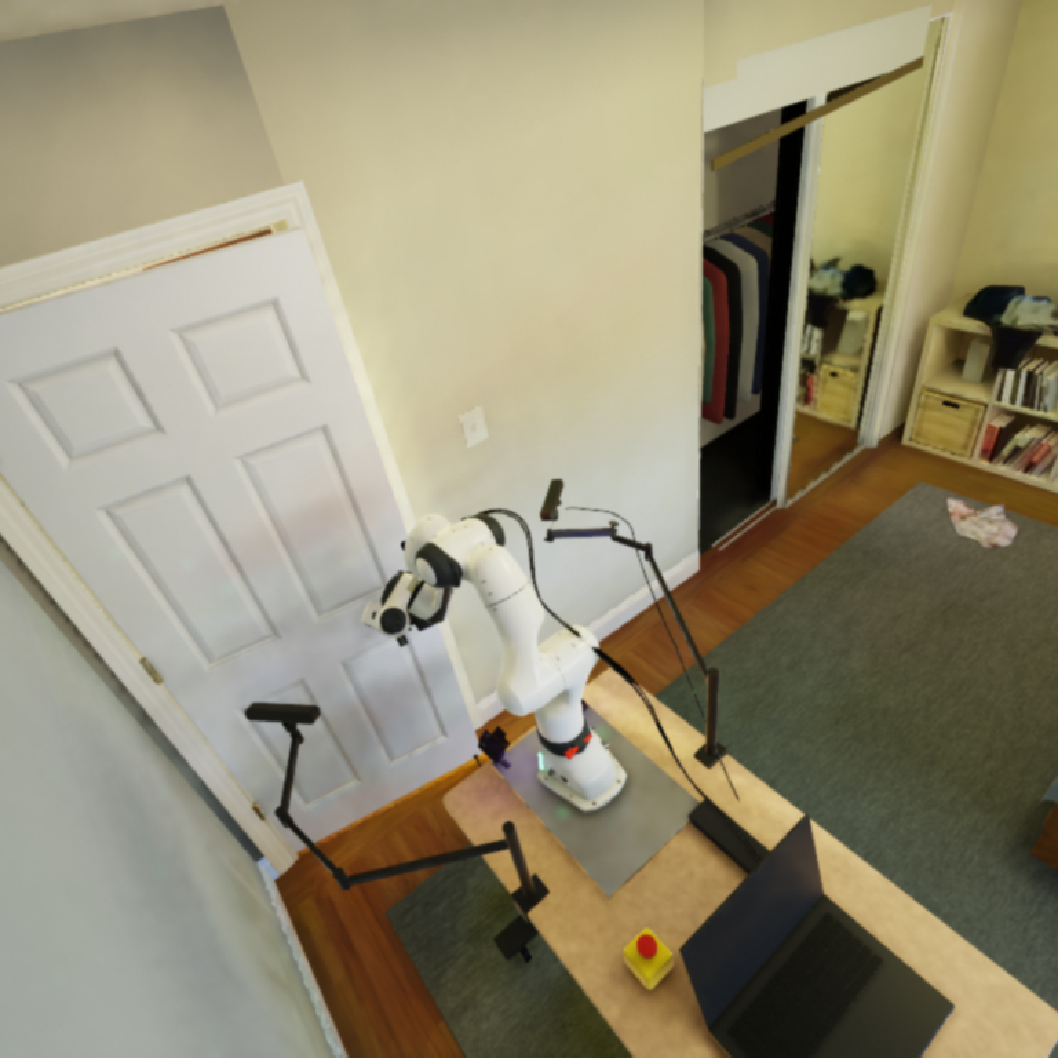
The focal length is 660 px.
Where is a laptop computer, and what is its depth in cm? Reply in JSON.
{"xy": [780, 948], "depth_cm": 125.1}
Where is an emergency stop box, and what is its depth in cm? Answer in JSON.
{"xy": [639, 955], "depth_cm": 124.6}
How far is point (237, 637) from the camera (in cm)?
186.6
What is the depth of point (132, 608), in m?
1.681
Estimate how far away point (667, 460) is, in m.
2.787
